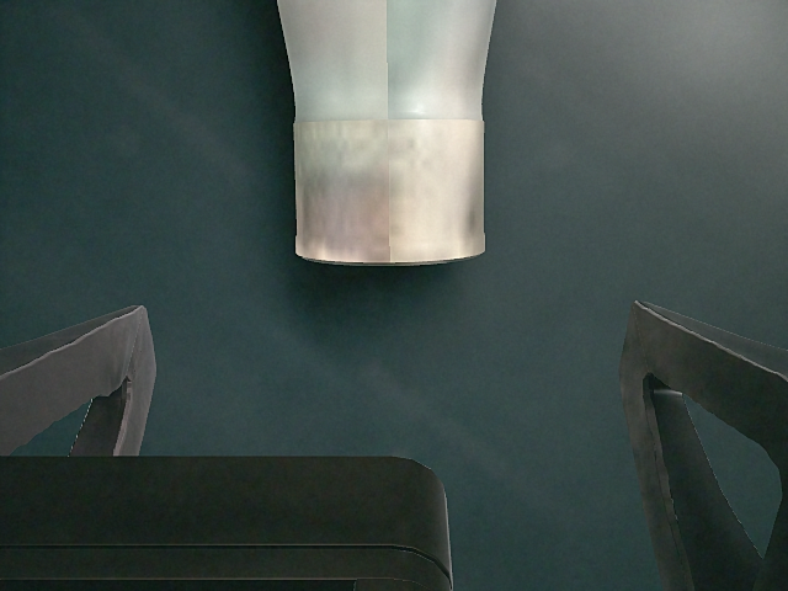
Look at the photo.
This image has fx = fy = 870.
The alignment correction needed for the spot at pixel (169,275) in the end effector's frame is 6.5 centimetres to the left and 3.7 centimetres down.
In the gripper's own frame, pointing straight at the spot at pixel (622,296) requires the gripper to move down.
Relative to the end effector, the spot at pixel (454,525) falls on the right.
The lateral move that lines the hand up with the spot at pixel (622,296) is 7.0 centimetres to the right.
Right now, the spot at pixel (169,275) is 12.3 centimetres from the gripper tips.
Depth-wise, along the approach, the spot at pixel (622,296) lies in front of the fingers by 9.7 centimetres.
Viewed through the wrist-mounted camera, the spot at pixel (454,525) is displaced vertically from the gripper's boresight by 10.9 centimetres down.
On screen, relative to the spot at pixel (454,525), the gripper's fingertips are higher.
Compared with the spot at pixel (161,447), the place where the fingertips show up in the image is higher.
